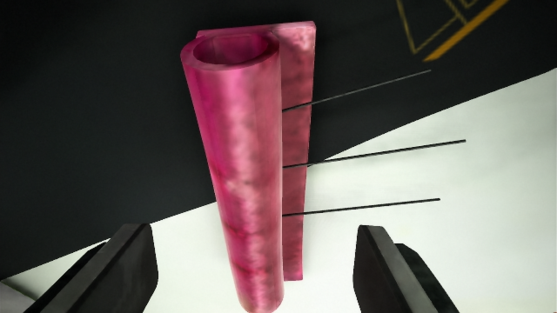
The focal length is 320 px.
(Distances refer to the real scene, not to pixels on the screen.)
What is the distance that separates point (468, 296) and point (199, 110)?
0.807 feet

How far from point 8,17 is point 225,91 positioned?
0.08 meters

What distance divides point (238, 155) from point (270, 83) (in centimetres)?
2.5

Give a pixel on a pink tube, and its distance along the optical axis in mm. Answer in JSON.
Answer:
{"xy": [235, 120], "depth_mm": 89}

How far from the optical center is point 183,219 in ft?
0.56

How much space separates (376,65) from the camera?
11.4 cm

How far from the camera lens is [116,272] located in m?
0.07

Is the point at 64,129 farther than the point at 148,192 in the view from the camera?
No

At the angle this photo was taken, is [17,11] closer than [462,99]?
Yes

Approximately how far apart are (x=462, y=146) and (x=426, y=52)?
2.11 inches

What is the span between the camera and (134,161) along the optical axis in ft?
0.46

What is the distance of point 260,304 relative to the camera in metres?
0.17

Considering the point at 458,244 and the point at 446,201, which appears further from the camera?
the point at 458,244

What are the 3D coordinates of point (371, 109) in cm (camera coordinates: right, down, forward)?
(3.7, -1.9, 12.6)

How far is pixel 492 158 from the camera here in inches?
5.78

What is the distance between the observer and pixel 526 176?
0.15 m

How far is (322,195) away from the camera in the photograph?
16.1 cm

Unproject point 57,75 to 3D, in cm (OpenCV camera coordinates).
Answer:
(-8.0, -2.9, 11.4)
